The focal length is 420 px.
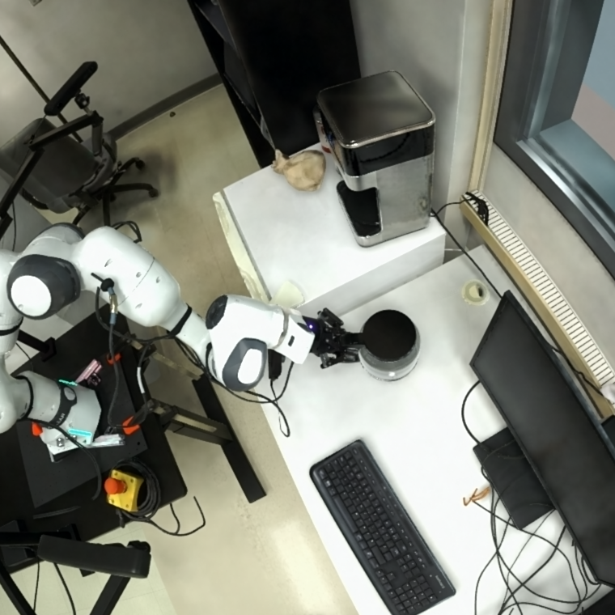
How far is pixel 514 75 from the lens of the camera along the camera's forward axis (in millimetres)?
651

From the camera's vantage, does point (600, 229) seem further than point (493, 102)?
No

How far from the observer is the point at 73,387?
935mm

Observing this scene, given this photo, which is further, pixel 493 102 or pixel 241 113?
pixel 241 113

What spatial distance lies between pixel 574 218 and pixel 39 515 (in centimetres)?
152.6

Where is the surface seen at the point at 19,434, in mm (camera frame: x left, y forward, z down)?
(890, 1036, 383)

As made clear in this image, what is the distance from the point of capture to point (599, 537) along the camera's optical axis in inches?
20.17

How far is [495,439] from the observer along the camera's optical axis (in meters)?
0.900

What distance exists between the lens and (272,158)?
232.9 cm

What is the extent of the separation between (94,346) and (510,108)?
121.9cm

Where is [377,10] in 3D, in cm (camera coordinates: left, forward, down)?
(-15.7, 81.3, -70.9)

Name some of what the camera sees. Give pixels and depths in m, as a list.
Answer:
- coffee machine (385, 153): 0.762 m
- computer monitor (581, 477): 0.518 m
- yellow emergency stop box (132, 494): 0.844 m
- mini fridge (246, 270): 1.095 m
- glass coffee pot (386, 359): 0.879 m
- black keyboard (410, 590): 0.786 m

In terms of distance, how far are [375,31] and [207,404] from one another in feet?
5.126

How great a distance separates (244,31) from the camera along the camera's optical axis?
0.847 metres

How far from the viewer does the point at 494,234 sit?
3.209 feet

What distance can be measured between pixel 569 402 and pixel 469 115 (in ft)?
2.053

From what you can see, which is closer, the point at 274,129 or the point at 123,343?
the point at 123,343

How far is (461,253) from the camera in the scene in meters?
1.360
